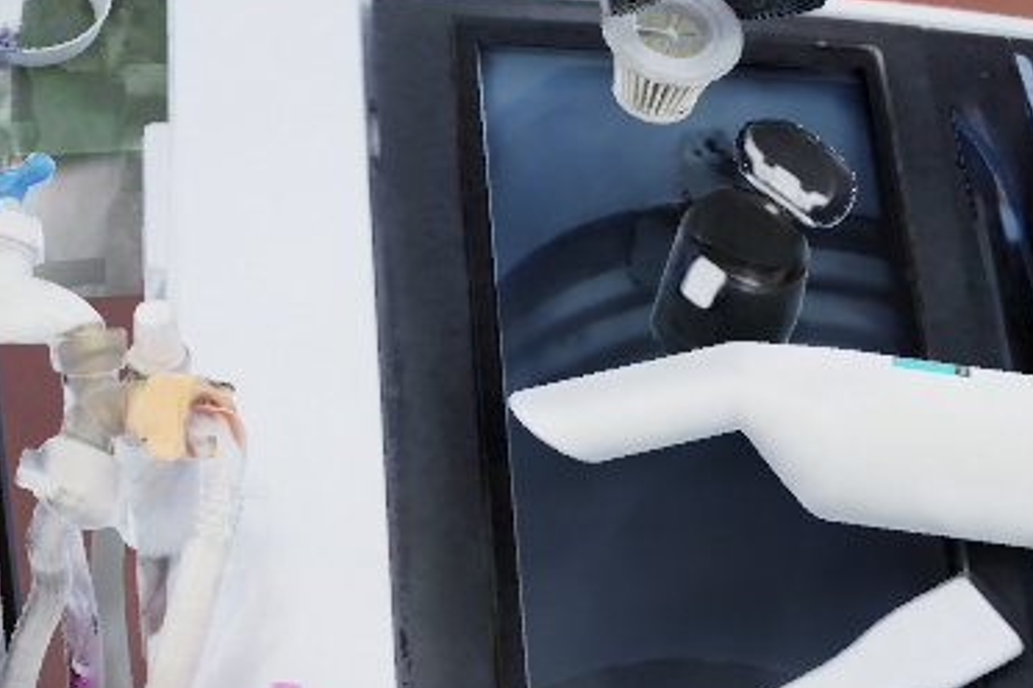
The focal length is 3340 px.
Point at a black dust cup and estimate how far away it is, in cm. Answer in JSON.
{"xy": [715, 256], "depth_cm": 156.3}
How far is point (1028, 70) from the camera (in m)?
1.709
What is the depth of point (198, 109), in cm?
159.6
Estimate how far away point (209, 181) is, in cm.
157.2
